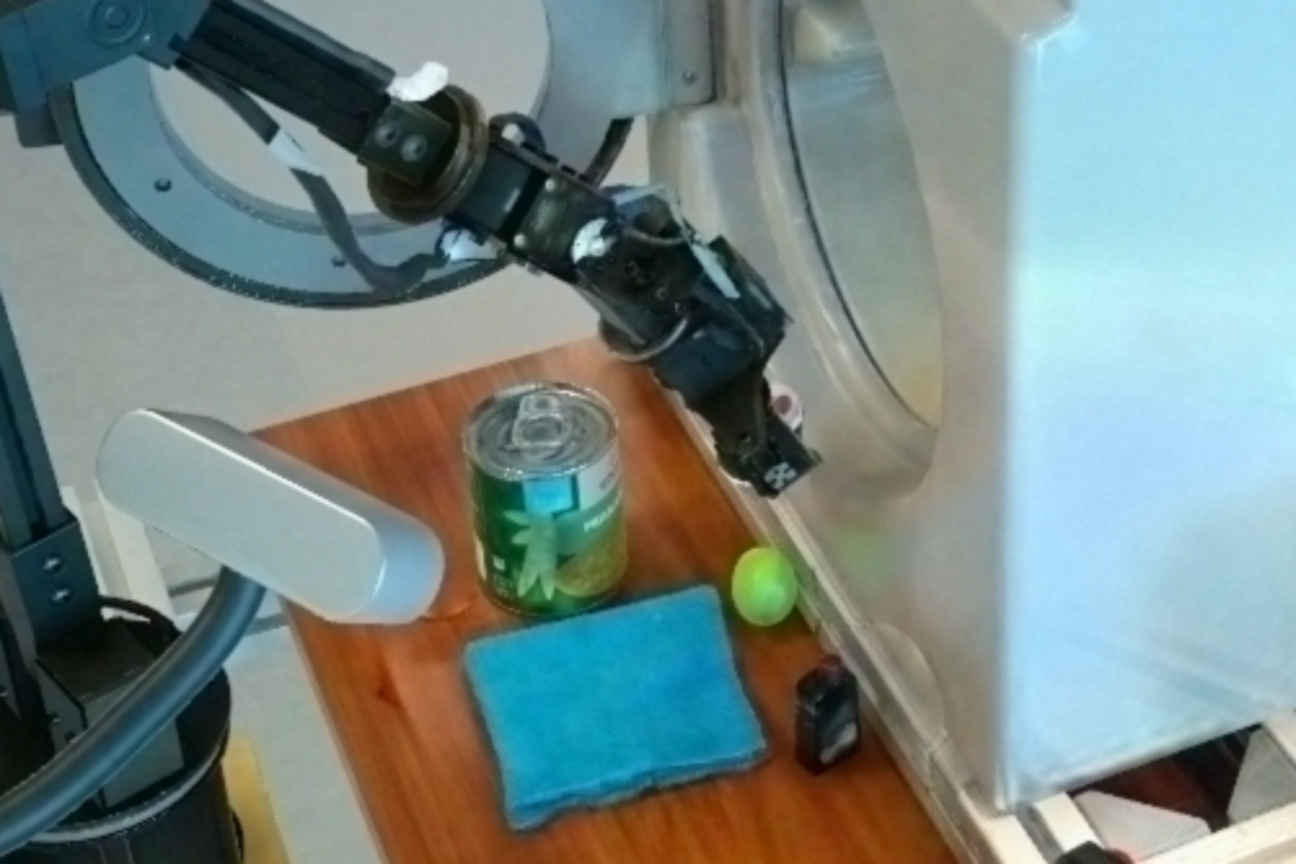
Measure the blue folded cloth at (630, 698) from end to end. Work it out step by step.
Physical size ≈ 10.5 cm
Edge pixels: (492, 738), (734, 669)
Size in the image = √((734 - 492)² + (738 - 669)²) = 252 px
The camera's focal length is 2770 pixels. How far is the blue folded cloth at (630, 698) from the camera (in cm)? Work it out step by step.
Depth = focal length · physical size / size in the image = 2770 · 10.5 / 252 = 115.4 cm
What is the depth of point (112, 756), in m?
0.632
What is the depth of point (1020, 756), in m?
1.040
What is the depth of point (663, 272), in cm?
102.4
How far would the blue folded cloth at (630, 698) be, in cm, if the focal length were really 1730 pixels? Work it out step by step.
Depth = focal length · physical size / size in the image = 1730 · 10.5 / 252 = 72.1 cm
